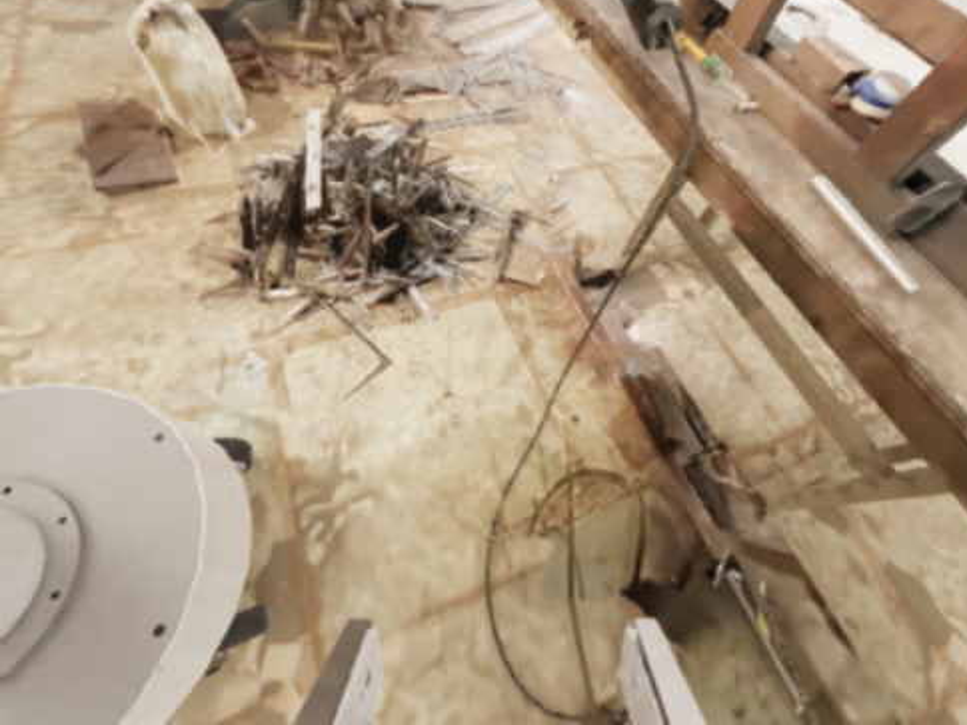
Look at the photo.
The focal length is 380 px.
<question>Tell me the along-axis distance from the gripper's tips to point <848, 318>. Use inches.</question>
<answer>11.6 in</answer>
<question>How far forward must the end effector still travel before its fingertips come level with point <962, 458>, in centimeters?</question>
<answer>22.3 cm</answer>
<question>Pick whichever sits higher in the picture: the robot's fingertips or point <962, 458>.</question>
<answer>Point <962, 458></answer>
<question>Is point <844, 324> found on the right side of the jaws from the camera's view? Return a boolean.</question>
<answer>True</answer>
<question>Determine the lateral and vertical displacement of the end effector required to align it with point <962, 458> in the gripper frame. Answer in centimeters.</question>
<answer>37.1 cm right / 8.2 cm down</answer>
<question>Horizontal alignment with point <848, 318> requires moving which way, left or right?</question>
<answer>Right</answer>
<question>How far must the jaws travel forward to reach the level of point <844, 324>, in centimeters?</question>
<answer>29.9 cm</answer>
